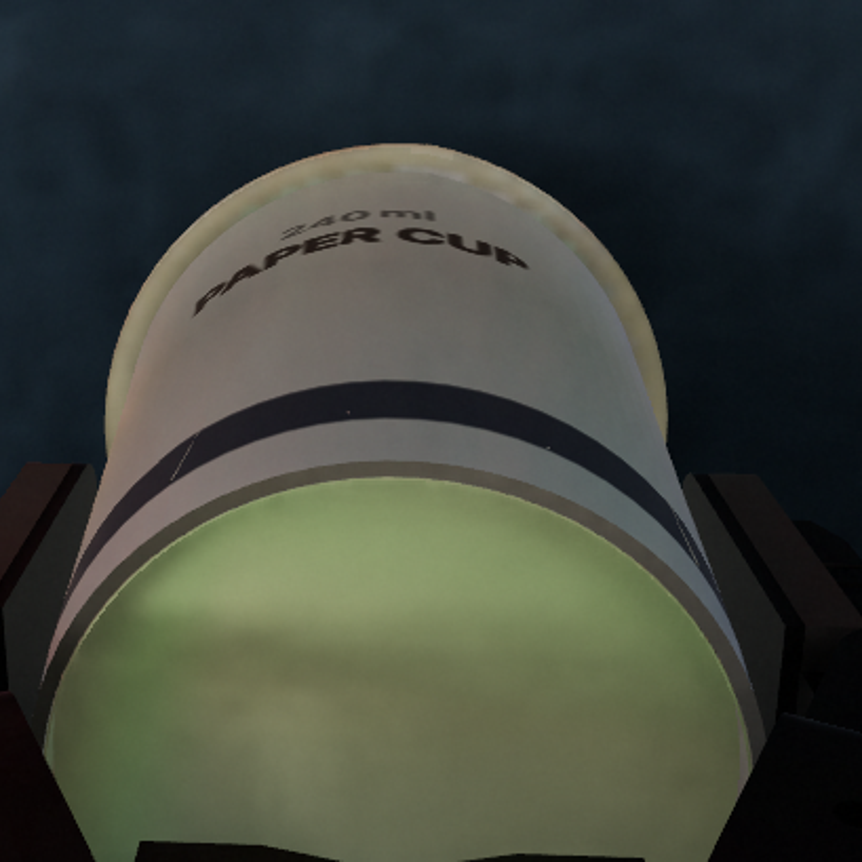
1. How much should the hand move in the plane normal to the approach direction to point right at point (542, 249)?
1.8 centimetres to the right / 3.0 centimetres up.
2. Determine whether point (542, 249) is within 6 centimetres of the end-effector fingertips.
Yes.
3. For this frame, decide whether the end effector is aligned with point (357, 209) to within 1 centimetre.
No.
